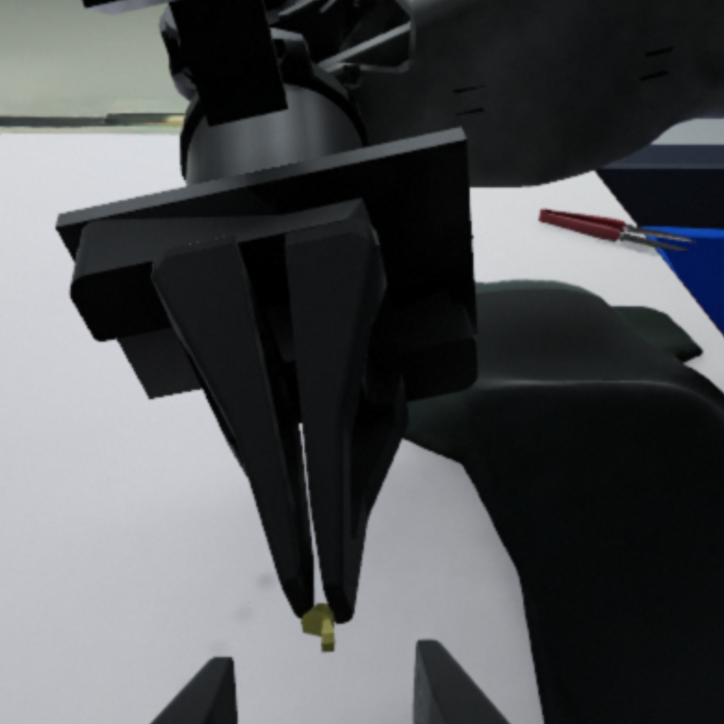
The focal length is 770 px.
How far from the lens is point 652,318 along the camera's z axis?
0.47m

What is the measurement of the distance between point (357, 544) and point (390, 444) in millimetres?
40

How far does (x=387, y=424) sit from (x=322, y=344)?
0.04m

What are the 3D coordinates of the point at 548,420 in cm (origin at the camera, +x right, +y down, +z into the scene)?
(8.0, 2.5, 33.2)

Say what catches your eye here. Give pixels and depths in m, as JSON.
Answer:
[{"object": "small yellow clip", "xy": [320, 619], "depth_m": 0.141}, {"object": "red handled thread snips", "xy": [585, 223], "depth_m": 0.571}]

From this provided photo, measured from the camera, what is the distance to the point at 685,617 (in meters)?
0.26

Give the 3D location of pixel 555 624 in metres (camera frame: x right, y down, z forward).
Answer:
(0.069, 0.093, 0.270)

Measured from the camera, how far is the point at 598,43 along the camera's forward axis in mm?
280

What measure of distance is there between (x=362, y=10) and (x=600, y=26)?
8.3cm

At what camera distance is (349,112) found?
245 millimetres

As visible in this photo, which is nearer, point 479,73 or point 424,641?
point 424,641

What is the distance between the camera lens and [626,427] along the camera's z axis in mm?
315

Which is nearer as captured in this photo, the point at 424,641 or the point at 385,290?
the point at 424,641

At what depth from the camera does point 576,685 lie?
0.822 feet

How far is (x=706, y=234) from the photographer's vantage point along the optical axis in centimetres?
79.8

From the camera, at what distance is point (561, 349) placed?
1.413 ft

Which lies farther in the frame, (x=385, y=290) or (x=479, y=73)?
(x=479, y=73)

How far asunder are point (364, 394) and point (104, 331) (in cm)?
6.5
